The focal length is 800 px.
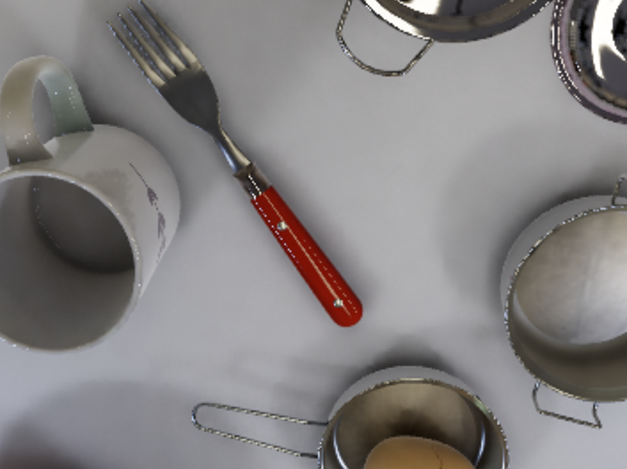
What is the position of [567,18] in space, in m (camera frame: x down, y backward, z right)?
(-0.099, -0.377, 0.115)

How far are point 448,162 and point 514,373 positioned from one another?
12.3 cm

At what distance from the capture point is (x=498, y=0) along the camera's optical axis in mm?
317

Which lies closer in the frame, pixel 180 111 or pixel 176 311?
pixel 180 111

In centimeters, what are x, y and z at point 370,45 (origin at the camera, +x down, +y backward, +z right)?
(-9.0, -38.7, 2.7)

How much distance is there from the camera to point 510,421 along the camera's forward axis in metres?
0.449

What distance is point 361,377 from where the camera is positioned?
17.38 inches

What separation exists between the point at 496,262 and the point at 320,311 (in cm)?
9.4

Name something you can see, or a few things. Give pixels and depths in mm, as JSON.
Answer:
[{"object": "white mug", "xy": [50, 210], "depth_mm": 406}, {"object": "utensil", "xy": [336, 295], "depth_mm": 412}]

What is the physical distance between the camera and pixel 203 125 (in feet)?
1.290

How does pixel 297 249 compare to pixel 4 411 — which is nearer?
pixel 297 249

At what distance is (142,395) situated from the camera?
44.6cm

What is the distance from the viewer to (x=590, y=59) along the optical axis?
1.244ft

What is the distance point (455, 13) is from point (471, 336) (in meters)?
0.183

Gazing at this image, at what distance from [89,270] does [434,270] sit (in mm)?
180

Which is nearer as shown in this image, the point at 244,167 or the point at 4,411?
the point at 244,167

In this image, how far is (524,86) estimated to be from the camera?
393 mm

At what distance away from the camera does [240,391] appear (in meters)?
0.445
